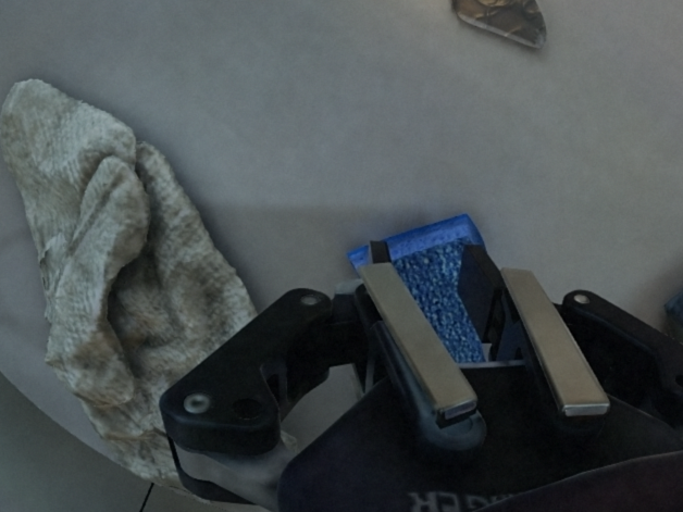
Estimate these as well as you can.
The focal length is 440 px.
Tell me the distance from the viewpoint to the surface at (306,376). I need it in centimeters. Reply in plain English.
Its depth is about 12.1 cm.
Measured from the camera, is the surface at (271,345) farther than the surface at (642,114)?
No
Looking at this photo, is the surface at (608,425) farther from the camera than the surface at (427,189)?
No
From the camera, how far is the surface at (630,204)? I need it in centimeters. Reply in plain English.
I'd estimate 21.0 cm.
